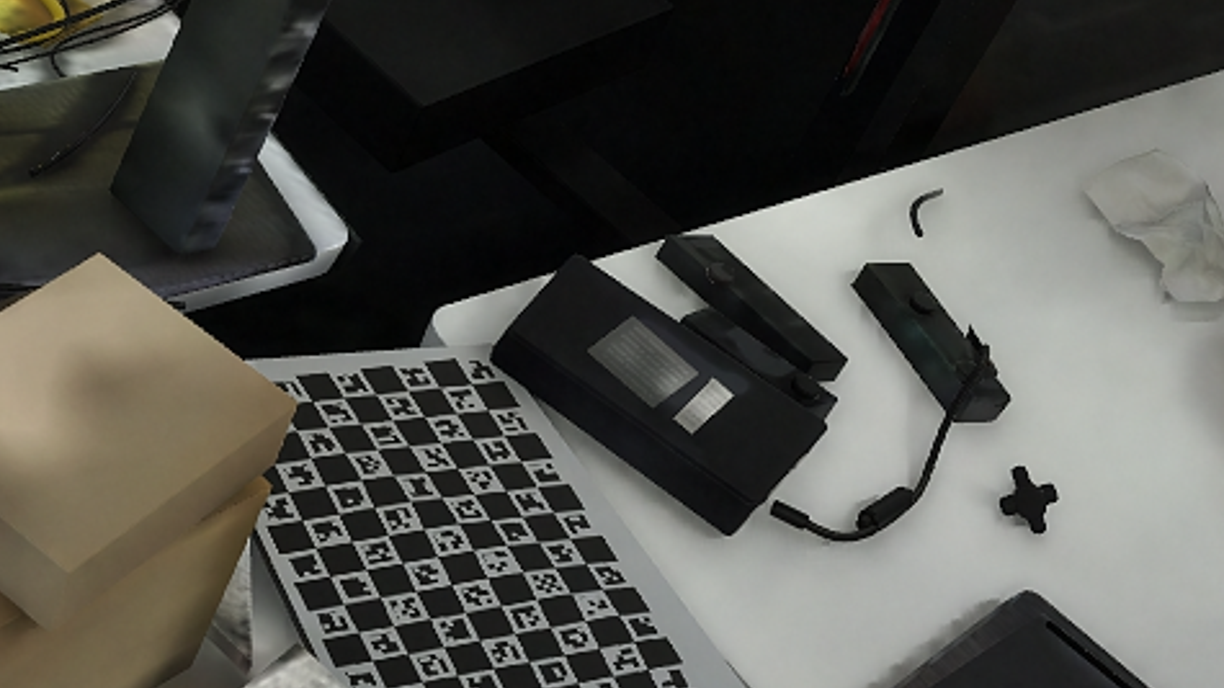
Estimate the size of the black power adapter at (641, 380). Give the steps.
Physical size ≈ 18.7 cm
Edges: (531, 299), (782, 484)
Size in the image = sqrt((782 - 531)^2 + (484 - 299)^2) = 312 px
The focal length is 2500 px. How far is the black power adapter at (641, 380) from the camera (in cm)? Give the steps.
Distance = focal length * physical size / size in the image = 2500 * 18.7 / 312 = 149.8 cm
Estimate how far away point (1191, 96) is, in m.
2.073
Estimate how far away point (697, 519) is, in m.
1.482
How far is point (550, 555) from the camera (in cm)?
140.8
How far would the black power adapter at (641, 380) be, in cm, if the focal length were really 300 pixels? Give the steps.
Distance = focal length * physical size / size in the image = 300 * 18.7 / 312 = 18.0 cm
